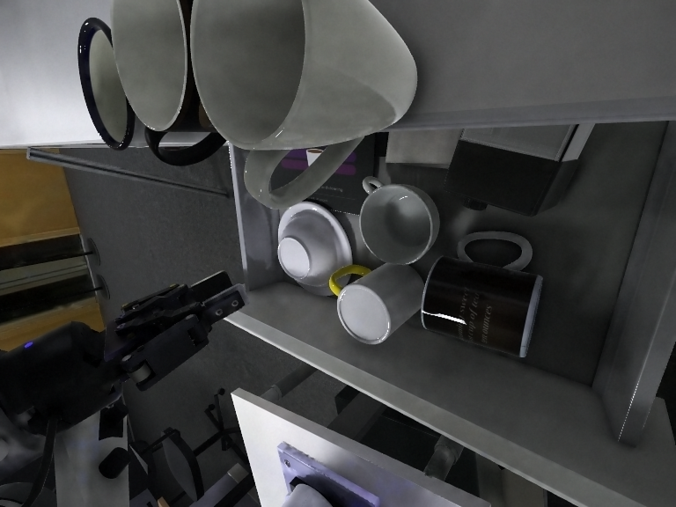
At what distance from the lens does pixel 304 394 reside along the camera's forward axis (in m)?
1.922

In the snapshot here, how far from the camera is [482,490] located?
712 millimetres

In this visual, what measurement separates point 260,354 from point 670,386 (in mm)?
1913

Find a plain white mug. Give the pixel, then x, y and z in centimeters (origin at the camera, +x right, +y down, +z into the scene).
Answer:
(350, 82), at (0.5, -6.4, 11.9)

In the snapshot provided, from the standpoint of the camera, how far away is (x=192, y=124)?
0.631 ft

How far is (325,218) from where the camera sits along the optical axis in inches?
19.56

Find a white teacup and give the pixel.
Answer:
(388, 221)

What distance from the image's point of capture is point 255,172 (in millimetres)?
152

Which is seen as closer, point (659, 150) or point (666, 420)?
point (659, 150)

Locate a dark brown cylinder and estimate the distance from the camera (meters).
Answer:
[504, 309], 0.297 meters

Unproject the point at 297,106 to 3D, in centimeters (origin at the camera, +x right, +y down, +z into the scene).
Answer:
(-1.4, -5.0, 10.8)

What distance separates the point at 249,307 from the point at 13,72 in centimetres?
79.7

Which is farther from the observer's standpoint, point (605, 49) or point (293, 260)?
point (293, 260)

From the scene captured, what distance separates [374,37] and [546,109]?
88 mm

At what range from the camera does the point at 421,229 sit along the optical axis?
40.8 centimetres

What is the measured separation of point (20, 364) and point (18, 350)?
17mm

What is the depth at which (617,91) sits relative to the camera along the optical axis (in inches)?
5.21

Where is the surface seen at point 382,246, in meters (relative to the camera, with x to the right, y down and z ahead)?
(0.058, -0.009, 0.416)

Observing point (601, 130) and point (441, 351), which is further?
point (441, 351)

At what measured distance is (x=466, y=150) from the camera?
0.286 m
